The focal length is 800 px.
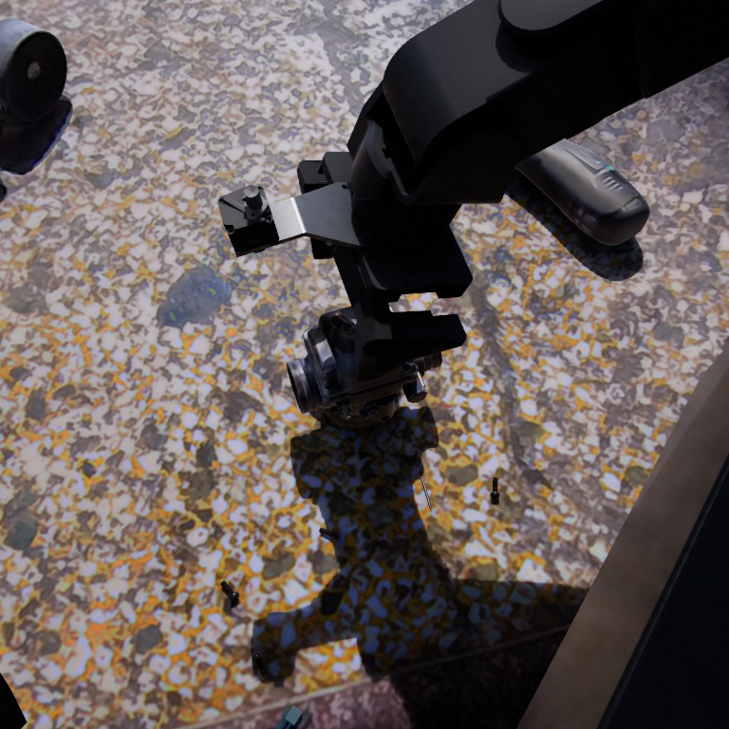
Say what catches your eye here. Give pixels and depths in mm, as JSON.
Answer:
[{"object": "grey carburetor", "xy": [364, 404], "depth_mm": 572}, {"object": "cordless drill", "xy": [614, 211], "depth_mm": 671}]

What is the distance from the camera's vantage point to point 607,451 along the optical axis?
2.032 feet

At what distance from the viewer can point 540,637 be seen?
55.4 cm

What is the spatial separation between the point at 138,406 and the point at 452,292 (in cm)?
29.4

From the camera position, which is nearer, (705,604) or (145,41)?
(705,604)

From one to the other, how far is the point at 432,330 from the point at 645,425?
25.8 centimetres

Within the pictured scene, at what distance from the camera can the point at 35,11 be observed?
2.759 ft

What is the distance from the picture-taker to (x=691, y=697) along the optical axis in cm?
30.1

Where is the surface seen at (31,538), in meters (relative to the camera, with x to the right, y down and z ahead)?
(-0.240, 0.126, 0.580)

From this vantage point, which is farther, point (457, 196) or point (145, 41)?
point (145, 41)

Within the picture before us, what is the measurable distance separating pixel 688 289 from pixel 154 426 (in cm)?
46.1

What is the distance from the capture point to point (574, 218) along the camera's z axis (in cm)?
70.0

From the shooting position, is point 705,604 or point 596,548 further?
point 596,548

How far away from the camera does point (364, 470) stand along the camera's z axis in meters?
0.609

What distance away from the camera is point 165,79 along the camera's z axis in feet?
2.619

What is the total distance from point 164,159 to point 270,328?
21.1 cm

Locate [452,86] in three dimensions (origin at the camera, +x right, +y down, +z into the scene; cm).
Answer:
(4.1, -12.9, 37.4)

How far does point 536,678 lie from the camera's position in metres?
0.541
